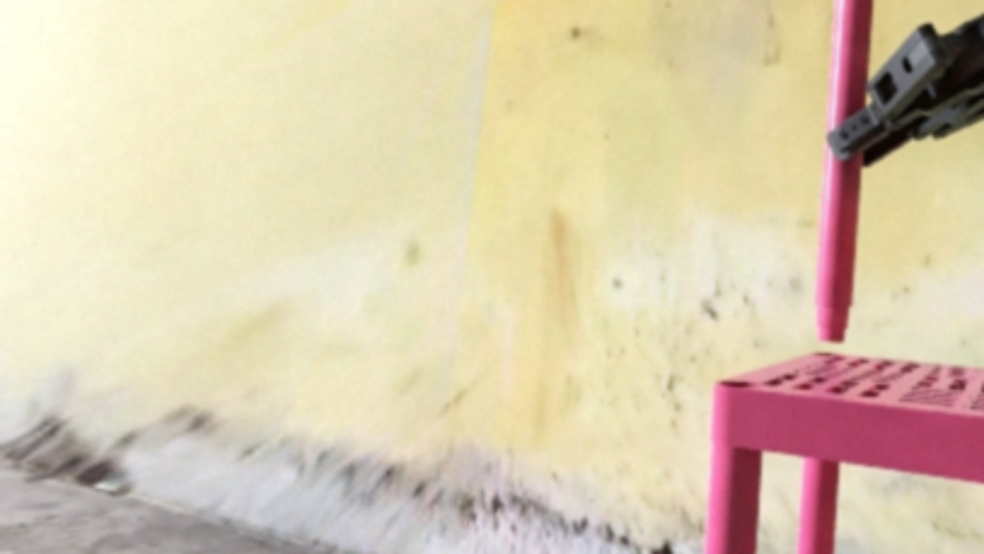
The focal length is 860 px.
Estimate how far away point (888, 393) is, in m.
0.414
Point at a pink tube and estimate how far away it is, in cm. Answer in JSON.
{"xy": [837, 315], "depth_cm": 57.3}
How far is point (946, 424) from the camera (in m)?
0.362
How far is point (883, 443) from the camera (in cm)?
37.3
